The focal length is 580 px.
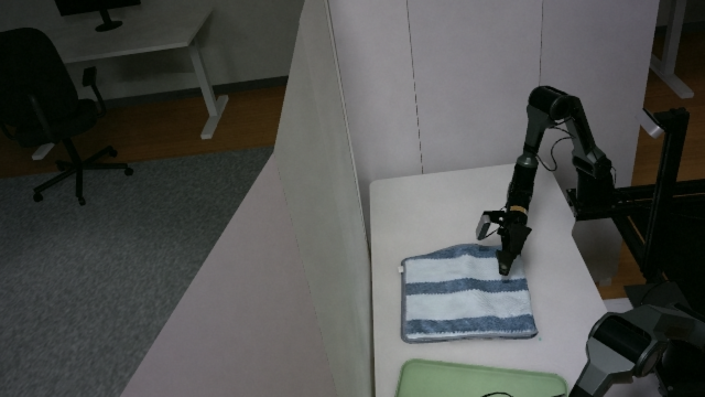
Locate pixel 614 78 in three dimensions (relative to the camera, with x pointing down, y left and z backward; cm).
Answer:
(-39.8, -87.2, -193.4)

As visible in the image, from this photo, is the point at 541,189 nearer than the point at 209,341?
No

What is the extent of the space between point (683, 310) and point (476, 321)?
0.467 metres

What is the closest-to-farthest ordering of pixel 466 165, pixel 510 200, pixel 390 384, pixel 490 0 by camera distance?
pixel 390 384, pixel 510 200, pixel 490 0, pixel 466 165

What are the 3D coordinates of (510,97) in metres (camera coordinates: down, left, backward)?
(-0.330, -0.518, -1.901)

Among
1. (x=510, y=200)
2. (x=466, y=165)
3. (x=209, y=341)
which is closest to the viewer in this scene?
(x=209, y=341)

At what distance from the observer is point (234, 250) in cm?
50.7

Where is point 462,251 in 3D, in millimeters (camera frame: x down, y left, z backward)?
(151, -310, -1642)

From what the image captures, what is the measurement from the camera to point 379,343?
1457mm

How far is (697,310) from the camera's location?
4.487 feet

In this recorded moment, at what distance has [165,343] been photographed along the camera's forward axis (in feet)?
1.343

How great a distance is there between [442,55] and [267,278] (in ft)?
4.572

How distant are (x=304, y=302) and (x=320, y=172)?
0.298 m

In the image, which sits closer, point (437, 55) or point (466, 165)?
point (437, 55)

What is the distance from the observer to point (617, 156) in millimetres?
2122

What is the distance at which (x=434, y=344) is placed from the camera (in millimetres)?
1429

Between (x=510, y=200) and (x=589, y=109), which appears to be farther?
(x=589, y=109)

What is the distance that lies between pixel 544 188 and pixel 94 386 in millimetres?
1987

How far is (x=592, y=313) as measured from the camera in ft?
4.706

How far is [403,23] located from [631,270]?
1.573m

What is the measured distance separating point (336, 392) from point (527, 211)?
0.884 meters

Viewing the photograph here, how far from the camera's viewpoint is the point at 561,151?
204.7 centimetres

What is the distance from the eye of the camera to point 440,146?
78.82 inches
